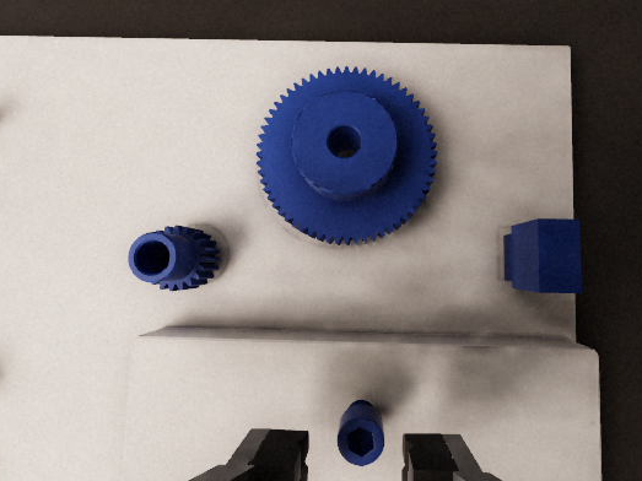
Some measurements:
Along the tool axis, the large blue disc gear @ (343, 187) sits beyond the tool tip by 7 millimetres.
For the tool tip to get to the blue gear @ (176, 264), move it 55 millimetres left, 51 millimetres up and 8 millimetres forward.
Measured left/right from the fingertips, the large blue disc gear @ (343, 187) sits 4 millimetres left.
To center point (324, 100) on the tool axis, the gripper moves 10 millimetres left and 103 millimetres up.
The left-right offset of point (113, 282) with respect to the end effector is 92 millimetres left.
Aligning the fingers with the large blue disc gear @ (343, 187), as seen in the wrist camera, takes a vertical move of 75 millimetres up.
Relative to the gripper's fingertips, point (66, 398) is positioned 107 millimetres left, 3 millimetres up and 29 millimetres forward.
